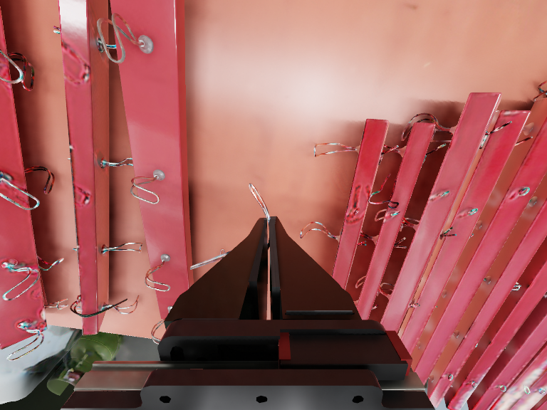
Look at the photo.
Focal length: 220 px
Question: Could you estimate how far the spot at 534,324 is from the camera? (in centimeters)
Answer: Estimated at 23.4 centimeters.

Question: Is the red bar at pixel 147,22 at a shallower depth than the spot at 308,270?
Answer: no

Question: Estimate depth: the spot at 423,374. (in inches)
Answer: 10.6 inches or so.

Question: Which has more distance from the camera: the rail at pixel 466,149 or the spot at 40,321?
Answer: The more distant is the spot at 40,321.

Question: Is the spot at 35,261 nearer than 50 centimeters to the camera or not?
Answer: yes

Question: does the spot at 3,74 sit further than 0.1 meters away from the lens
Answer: yes

